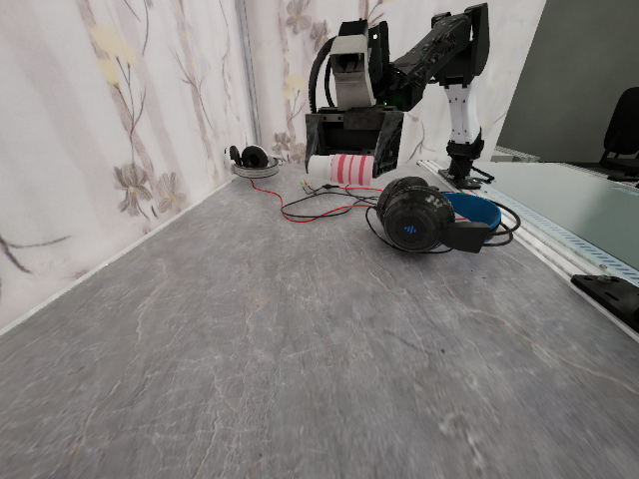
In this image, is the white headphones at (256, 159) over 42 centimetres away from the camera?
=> Yes
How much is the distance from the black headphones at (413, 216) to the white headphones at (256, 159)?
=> 68.7 centimetres
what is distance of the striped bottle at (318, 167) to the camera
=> 26.4 centimetres
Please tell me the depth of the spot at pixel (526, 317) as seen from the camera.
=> 28.9 centimetres
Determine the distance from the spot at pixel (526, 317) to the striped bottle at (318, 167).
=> 31.2 centimetres
